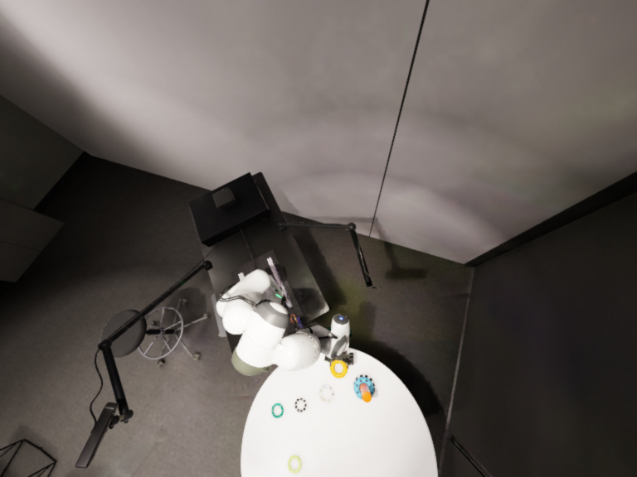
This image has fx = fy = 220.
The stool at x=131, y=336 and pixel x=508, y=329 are 2.75 meters apart.
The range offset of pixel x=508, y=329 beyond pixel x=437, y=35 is 0.75 meters.
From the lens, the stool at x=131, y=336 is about 1.74 meters away.
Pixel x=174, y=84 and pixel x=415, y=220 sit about 2.00 meters from each other.
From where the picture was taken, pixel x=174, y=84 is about 1.45 meters away.
